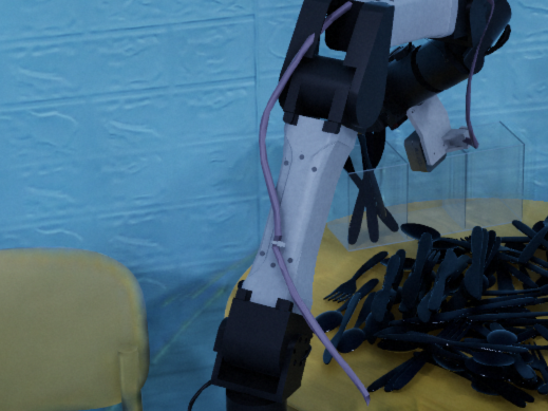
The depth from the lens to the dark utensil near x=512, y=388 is 9.6 feet.
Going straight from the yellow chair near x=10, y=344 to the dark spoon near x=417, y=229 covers 1.6 feet.
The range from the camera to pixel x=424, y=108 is 10.3 feet.
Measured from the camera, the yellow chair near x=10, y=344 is 10.5 feet away.
